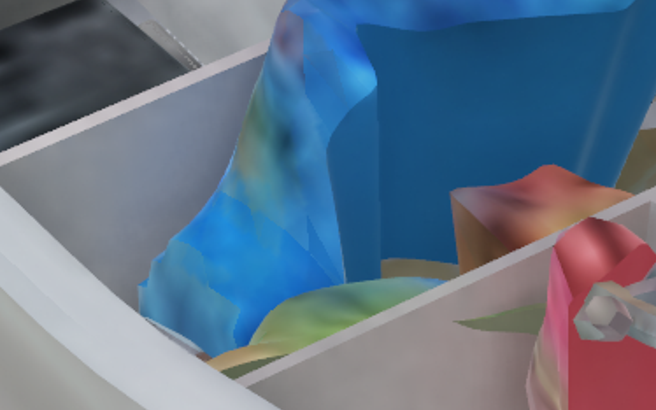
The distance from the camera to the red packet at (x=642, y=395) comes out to 543mm.
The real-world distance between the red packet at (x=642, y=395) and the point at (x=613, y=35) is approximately 48mm.
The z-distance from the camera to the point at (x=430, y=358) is 548mm.
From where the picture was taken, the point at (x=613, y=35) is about 573mm away.
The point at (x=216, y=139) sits 581mm from the camera.
